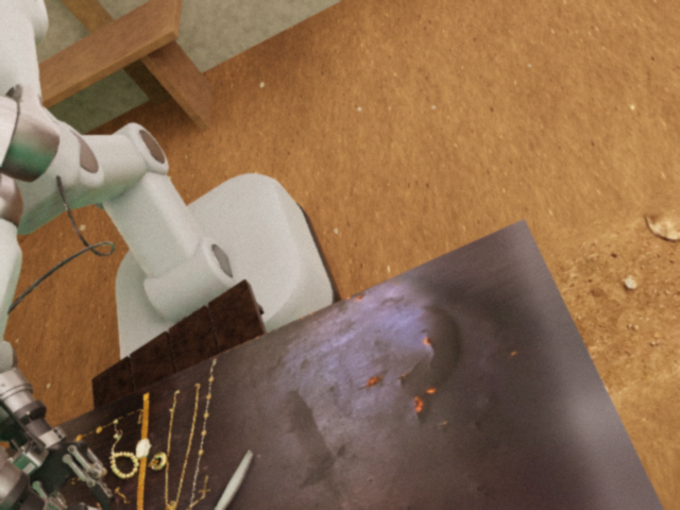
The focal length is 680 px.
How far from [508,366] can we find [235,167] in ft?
6.021

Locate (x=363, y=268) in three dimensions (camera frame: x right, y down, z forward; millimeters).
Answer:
(67, 37, 1928)

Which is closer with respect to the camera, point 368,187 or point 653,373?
point 653,373

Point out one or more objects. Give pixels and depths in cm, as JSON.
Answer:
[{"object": "grey handled fork", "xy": [230, 492], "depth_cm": 87.7}, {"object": "gold bead bracelet", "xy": [128, 476], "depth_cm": 97.4}]

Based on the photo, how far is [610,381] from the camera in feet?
4.700

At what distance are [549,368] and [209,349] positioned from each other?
2.654 ft

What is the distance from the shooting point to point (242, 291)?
146.0cm

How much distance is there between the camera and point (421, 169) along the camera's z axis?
80.46 inches

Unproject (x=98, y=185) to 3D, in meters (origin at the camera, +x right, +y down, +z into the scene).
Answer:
(-0.468, -0.135, 1.325)

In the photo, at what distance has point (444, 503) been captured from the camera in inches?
29.56

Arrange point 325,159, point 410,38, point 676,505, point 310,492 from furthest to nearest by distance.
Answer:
1. point 410,38
2. point 325,159
3. point 676,505
4. point 310,492

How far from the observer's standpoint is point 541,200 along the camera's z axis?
177.7 centimetres

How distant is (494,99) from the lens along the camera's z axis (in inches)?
81.43

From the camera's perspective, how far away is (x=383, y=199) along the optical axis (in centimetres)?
204.7

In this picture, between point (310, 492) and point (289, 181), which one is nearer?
point (310, 492)

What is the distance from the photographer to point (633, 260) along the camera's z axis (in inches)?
61.52

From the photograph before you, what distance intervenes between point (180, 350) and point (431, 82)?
1.281 meters

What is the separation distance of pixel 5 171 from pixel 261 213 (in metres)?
1.019
